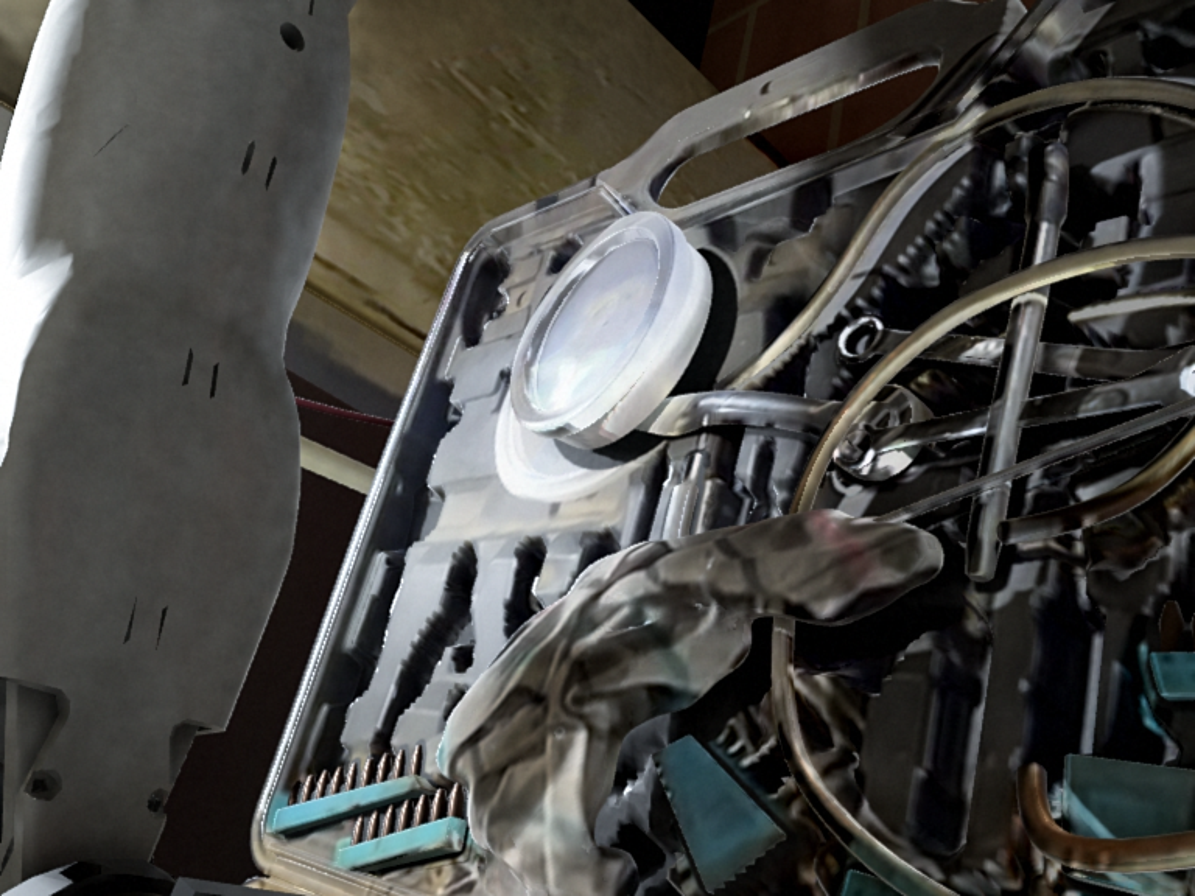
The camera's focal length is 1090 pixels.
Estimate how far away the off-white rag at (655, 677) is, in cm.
33.1
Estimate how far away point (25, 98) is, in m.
0.345
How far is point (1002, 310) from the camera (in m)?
0.348
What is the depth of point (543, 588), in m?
0.442
